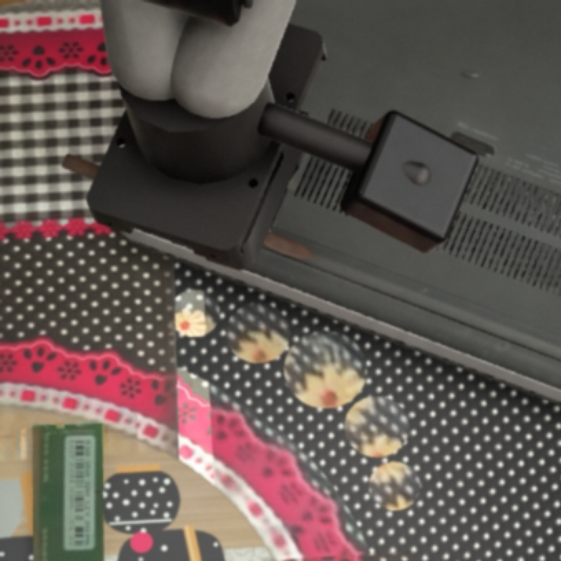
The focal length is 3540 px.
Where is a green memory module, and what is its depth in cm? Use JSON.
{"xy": [63, 505], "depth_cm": 151.3}
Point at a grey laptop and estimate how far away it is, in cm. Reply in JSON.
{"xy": [468, 360], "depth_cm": 153.1}
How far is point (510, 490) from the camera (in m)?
1.526
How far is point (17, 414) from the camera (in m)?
1.529
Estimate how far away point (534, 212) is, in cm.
154.5
